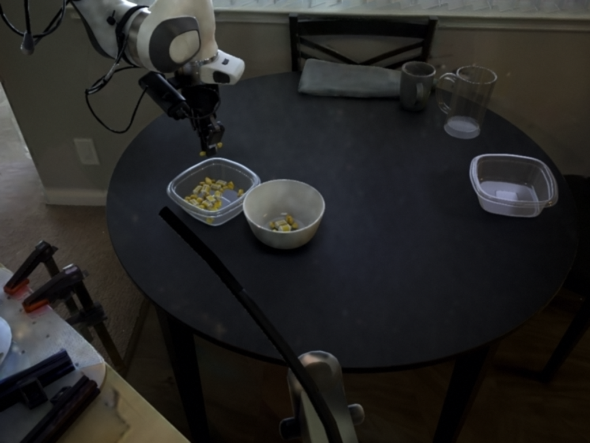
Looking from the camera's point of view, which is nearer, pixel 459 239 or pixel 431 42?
pixel 459 239

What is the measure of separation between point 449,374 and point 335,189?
83.7 centimetres

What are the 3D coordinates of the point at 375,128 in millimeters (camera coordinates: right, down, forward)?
(215, -247, 1343)

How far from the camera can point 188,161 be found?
4.033 ft

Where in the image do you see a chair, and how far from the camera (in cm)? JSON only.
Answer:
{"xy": [332, 26], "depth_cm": 162.9}

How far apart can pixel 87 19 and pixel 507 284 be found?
86.5cm

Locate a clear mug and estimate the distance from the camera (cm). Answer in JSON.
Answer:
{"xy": [478, 85], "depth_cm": 120.2}

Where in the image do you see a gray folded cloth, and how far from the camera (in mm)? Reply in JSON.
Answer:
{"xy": [343, 85], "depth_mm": 1488}

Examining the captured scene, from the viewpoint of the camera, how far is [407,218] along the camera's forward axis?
1078mm

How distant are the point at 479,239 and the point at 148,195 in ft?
2.355

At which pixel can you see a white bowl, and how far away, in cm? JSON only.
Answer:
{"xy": [302, 211], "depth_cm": 106.4}

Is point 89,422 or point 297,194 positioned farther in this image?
point 297,194

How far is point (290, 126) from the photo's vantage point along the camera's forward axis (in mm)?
1349

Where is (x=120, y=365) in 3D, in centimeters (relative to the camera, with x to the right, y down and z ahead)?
(-35.5, 29.3, 103.3)

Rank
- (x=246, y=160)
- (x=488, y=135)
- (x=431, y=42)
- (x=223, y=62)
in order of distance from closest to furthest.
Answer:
(x=223, y=62) → (x=246, y=160) → (x=488, y=135) → (x=431, y=42)

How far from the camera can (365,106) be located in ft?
4.688

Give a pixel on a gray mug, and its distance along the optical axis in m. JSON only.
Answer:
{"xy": [416, 82], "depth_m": 1.340}

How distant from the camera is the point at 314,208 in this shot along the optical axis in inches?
40.77

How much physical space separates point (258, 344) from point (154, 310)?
1.072 m

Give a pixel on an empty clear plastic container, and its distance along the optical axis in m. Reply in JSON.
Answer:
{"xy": [514, 195], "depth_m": 1.134}

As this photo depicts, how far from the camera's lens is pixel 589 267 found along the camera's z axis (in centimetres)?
136.3

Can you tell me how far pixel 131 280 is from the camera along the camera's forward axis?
0.959 meters

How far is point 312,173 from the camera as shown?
3.923 ft
